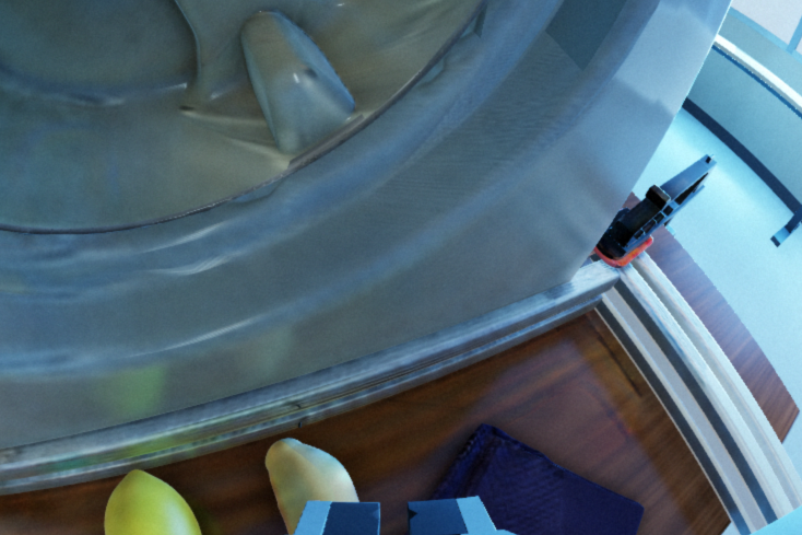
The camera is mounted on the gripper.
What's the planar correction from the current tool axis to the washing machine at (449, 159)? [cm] right by 1.9 and up by 9.4
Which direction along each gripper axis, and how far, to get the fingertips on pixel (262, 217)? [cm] left by 4.2, up by 7.6 and forward by 4.8
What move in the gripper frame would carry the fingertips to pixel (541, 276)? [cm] right by 7.3, up by 6.0 and forward by 10.9
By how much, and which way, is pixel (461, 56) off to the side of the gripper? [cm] right by 2.2
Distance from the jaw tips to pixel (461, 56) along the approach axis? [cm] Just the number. 3.2
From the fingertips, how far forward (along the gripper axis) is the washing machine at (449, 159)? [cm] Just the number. 4.6
